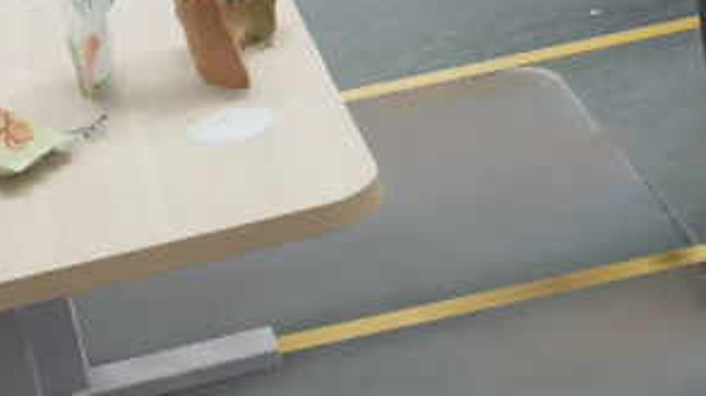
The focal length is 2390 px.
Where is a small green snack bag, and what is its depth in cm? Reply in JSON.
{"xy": [1, 128], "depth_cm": 205.2}
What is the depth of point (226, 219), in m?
1.870
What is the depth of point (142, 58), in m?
2.249
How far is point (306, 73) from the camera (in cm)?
213.1
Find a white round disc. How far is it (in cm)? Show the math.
Pixel: (238, 128)
Opposite edges: (187, 138), (275, 116)
Span in pixels = sqrt((275 - 187)^2 + (138 - 116)^2) = 91 px
Actual span ≈ 7.8 cm
Distance from the camera = focal length * actual span / span in pixels = 2390 * 7.8 / 91 = 204.9 cm
